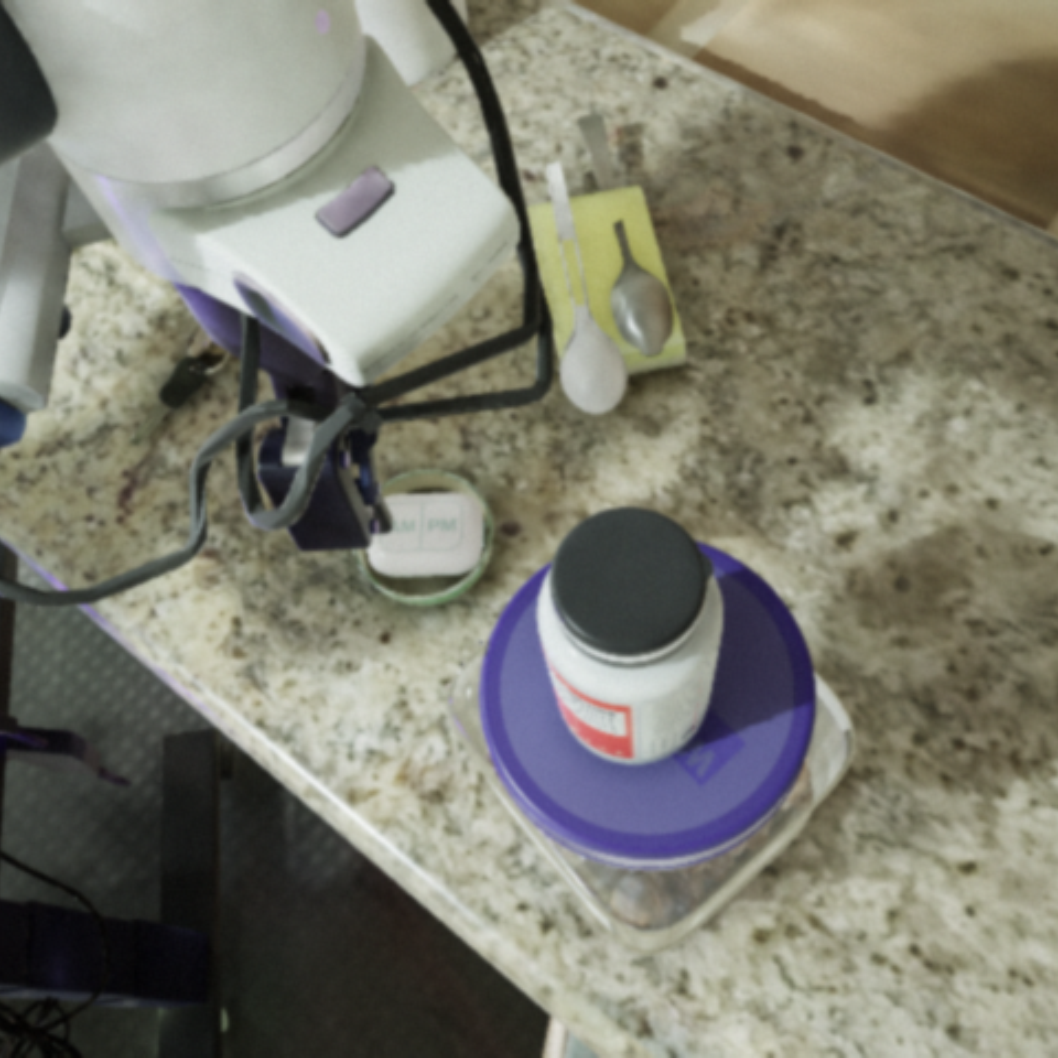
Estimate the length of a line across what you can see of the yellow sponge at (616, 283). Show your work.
Physical size ≈ 4.7 cm
Edge pixels: (586, 292), (665, 270)
Apparent size = sqrt((665 - 586)^2 + (292 - 270)^2) = 82 px
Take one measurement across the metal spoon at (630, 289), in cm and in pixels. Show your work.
Physical size ≈ 2.9 cm
Edge pixels: (610, 295), (662, 282)
Apparent size = sqrt((662 - 610)^2 + (295 - 282)^2) = 54 px
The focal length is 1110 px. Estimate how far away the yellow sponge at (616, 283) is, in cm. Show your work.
Depth = focal length * physical size / apparent size = 1110 * 4.7 / 82 = 63.6 cm
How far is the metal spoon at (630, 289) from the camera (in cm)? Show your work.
Depth = focal length * physical size / apparent size = 1110 * 2.9 / 54 = 59.6 cm
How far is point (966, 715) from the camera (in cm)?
53.1
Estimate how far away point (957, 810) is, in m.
0.514
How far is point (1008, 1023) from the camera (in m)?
0.476
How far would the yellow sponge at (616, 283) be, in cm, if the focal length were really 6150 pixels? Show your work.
Depth = focal length * physical size / apparent size = 6150 * 4.7 / 82 = 352.5 cm
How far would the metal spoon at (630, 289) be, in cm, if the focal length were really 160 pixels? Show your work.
Depth = focal length * physical size / apparent size = 160 * 2.9 / 54 = 8.6 cm
